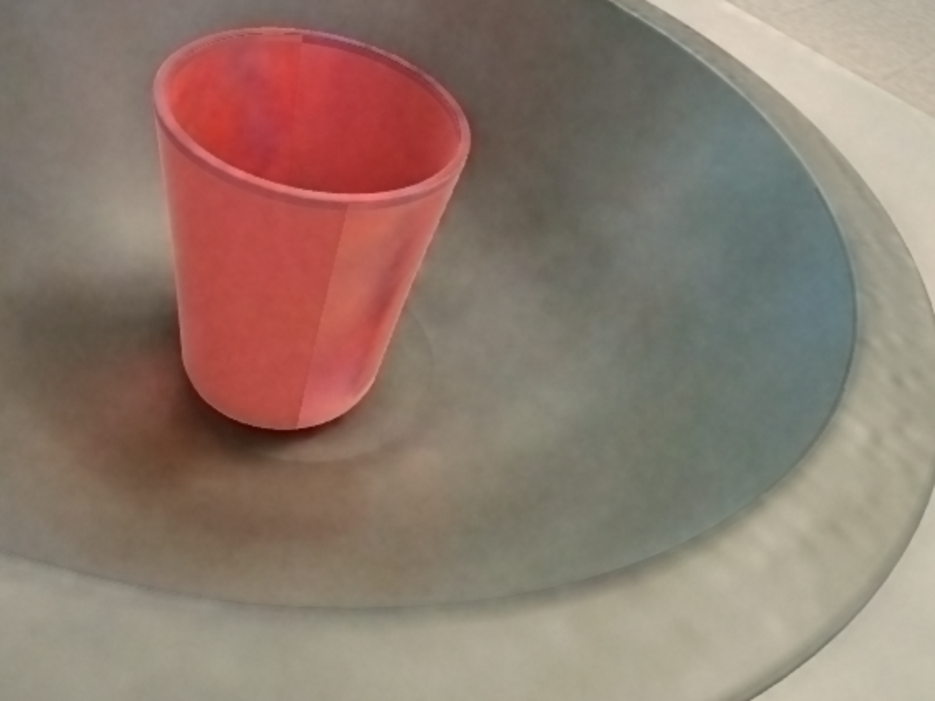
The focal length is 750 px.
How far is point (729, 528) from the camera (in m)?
0.062
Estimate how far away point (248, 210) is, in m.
0.089
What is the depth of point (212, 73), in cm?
11.0
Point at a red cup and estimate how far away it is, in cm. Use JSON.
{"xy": [294, 197], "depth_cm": 8.7}
